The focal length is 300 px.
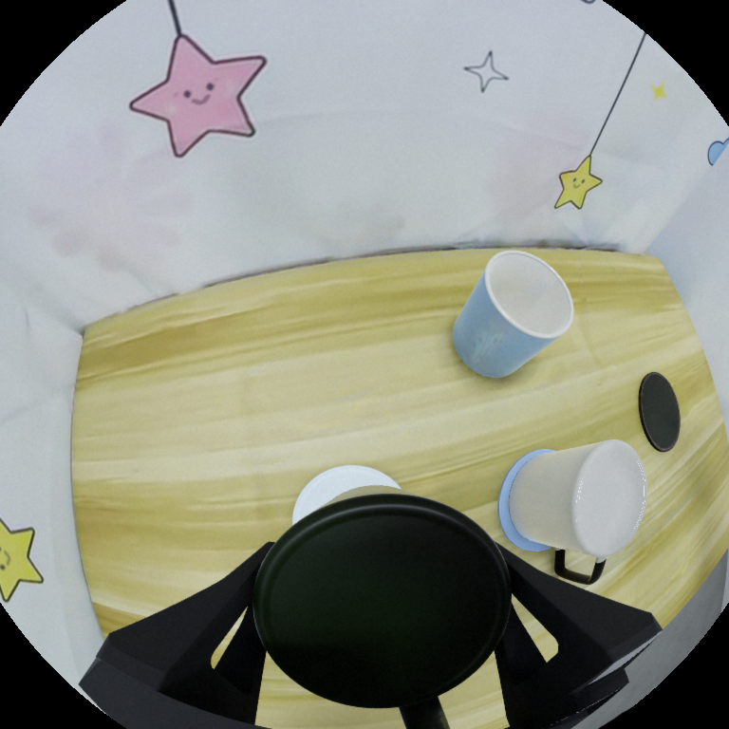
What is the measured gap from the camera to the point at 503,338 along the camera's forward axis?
8.07 inches

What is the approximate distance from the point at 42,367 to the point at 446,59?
0.49 meters

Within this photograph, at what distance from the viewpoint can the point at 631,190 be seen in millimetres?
248

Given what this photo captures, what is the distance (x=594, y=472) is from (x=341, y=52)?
326 millimetres

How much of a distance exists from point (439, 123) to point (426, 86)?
37mm

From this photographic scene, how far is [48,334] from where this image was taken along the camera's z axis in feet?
0.71

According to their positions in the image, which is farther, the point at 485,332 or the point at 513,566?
the point at 485,332

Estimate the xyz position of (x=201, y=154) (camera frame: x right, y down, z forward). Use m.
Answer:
(-0.131, -0.169, 0.174)

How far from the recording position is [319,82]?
0.14 m

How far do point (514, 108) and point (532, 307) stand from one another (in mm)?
187

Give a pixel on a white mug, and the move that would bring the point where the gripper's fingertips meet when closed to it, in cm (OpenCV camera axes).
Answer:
(542, 498), offset (12.3, 2.2, 7.6)

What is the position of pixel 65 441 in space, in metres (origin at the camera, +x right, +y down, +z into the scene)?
(-0.357, 0.093, 0.223)

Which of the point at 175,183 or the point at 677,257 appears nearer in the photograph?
the point at 175,183

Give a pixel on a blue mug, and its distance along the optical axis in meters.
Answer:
(501, 316), 0.191 meters

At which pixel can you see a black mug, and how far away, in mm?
(355, 600), 67 mm

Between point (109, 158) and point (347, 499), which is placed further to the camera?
point (109, 158)

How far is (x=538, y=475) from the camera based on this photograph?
19.6 centimetres

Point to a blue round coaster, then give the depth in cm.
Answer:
(516, 536), 21.3 cm

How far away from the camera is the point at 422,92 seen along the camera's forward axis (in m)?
0.16

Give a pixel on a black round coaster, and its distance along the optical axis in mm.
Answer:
(664, 434), 244 mm

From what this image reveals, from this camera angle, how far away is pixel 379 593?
0.07 m

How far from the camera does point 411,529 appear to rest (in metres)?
0.07
